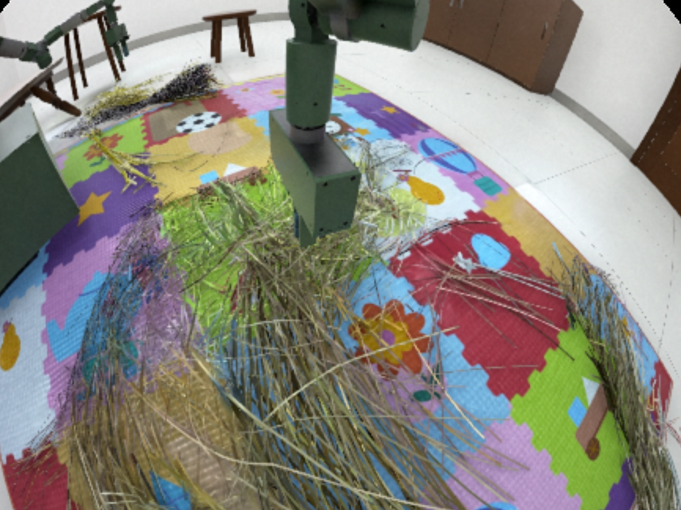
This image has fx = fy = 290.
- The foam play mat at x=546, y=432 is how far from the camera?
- 0.298 meters
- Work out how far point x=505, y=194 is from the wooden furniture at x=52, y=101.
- 1.736 meters
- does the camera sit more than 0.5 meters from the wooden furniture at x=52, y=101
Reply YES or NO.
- YES
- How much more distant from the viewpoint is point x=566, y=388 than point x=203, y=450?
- 0.081 meters
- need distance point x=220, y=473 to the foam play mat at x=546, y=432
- 0.450 meters
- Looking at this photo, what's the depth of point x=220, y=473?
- 0.248 meters
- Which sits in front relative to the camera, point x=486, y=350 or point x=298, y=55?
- Point x=298, y=55
